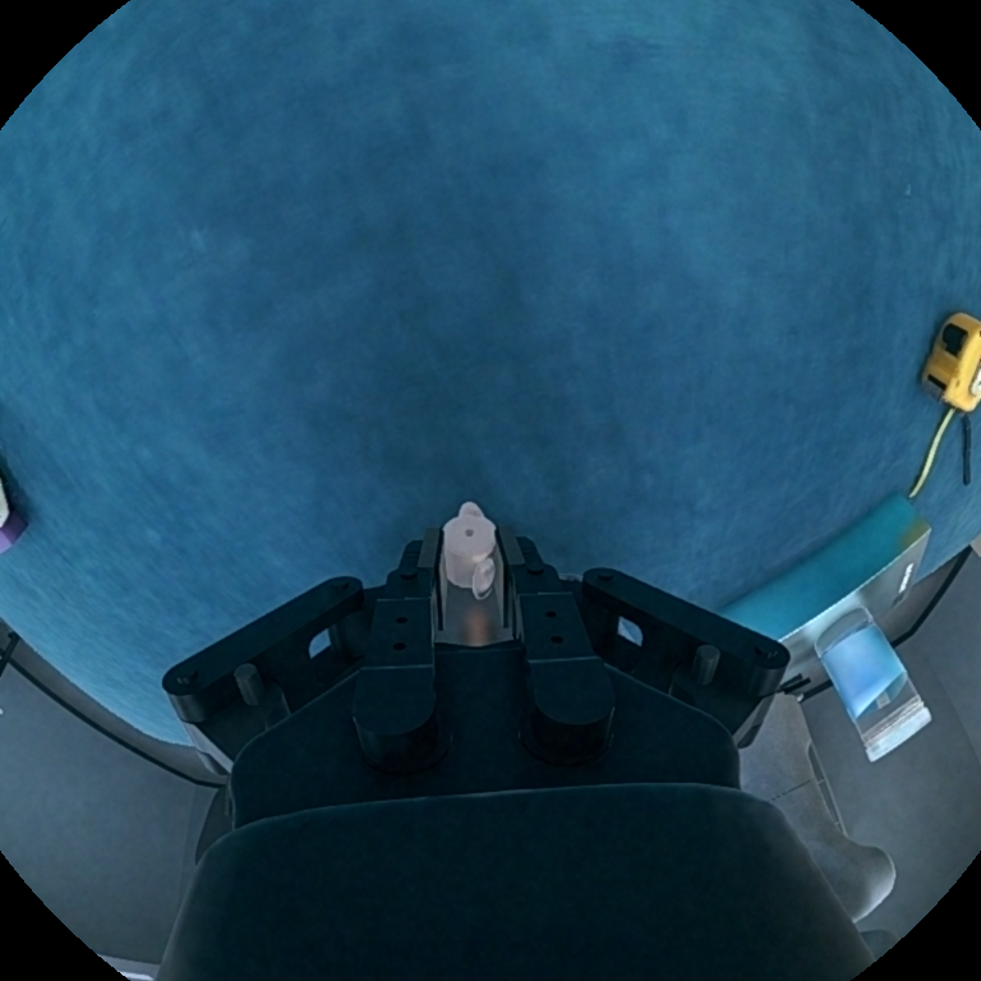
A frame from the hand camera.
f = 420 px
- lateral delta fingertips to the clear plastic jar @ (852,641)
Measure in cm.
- With respect to the gripper tips, the lateral displacement of the clear plastic jar @ (852,641) is 27.2 cm to the right.
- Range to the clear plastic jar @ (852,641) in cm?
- Measured from the camera, the clear plastic jar @ (852,641) is 21.0 cm away.
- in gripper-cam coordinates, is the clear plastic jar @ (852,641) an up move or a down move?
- In this camera frame, the fingers aim at the clear plastic jar @ (852,641) once they move down.
